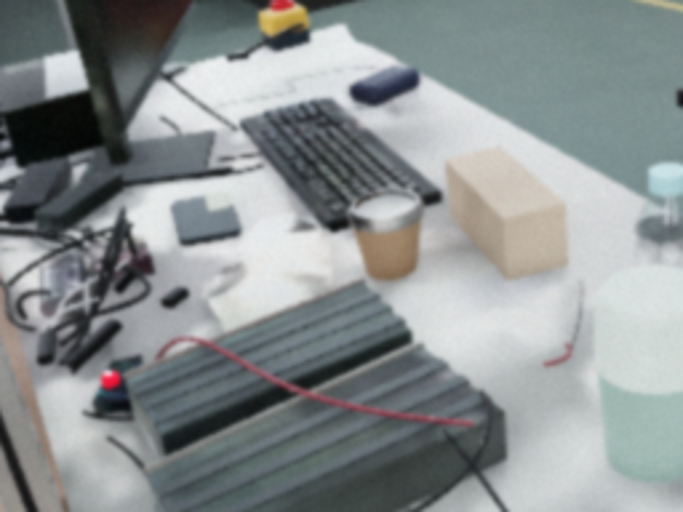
Question: Compare the depth of the pale carton at 521,201 and the tumbler at 662,350; which is closer to the camera?
Answer: tumbler

Question: hey which is further back, the takeaway coffee cup at 398,209 or the keyboard at 292,145
Answer: keyboard

Question: Order the spot at 604,508 and the spot at 145,33 by distance to the camera: which is closest?
Answer: spot at 604,508

Question: So which is further, the spot at 358,188 or the spot at 65,65?
Answer: spot at 65,65

Question: Estimate the camera's range to the spot at 316,246. Use millimetres.
Answer: 1163

Question: Checking: how far is the spot at 268,198 from my camera right now (millimetres)?
Answer: 1325

